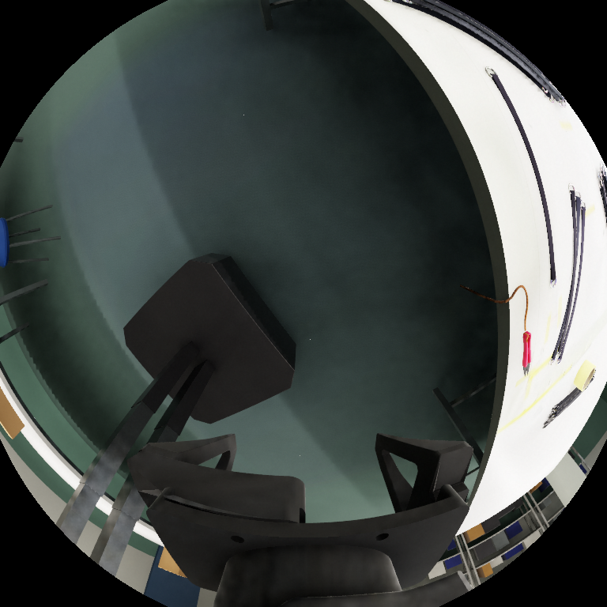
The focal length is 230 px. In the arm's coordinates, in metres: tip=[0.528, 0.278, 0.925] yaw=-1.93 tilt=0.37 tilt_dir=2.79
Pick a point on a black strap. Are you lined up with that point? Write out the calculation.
Black strap: at (545, 213)
Spot straight below the gripper: (303, 261)
Error right in the image ≈ 0.368 m
Error up in the image ≈ 0.207 m
Image right, in the arm's axes = (cos(yaw), sin(yaw)) = (cos(-1.93), sin(-1.93)) = (-0.352, -0.936)
Image up, in the arm's axes = (-sin(yaw), cos(yaw)) = (0.936, -0.352)
Move = error right · image right + error up · image up = 0.368 · (-0.352, -0.936) + 0.207 · (0.936, -0.352) = (0.064, -0.417) m
Target = tip + move = (0.528, 0.278) + (0.064, -0.417) = (0.592, -0.139) m
Length of the move = √(0.064² + (-0.417)²) = 0.422 m
Lined up (within 0.02 m)? 0.422 ≥ 0.02, so no
